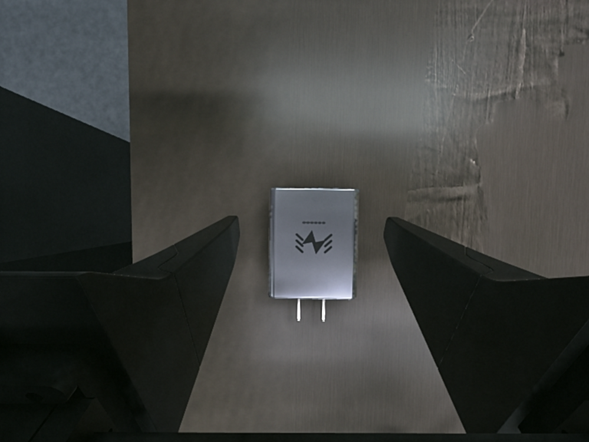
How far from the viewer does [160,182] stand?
0.143 m

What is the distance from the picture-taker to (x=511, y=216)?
14.2 cm

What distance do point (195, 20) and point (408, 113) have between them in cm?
13.0

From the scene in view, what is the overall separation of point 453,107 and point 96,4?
4.136 feet

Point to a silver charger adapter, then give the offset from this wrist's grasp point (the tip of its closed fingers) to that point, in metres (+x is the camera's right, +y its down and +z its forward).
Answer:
[323,245], offset (0.005, 0.009, 0.003)

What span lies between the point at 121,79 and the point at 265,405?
1.109 metres

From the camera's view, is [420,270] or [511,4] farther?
[511,4]

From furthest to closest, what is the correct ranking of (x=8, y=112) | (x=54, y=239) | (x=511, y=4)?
1. (x=54, y=239)
2. (x=8, y=112)
3. (x=511, y=4)

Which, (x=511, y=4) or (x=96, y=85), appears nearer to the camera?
(x=511, y=4)

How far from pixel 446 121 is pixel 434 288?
10.8cm

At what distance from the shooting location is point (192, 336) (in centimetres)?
7.2

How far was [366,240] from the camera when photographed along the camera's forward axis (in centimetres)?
14.3

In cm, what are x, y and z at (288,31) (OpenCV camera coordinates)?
(-0.3, -10.6, 14.0)

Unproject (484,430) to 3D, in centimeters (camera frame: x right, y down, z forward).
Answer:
(4.7, 5.2, 6.3)

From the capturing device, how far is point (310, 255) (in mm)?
116

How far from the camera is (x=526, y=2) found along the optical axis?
5.47 inches

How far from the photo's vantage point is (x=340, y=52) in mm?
140

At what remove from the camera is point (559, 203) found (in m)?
0.142
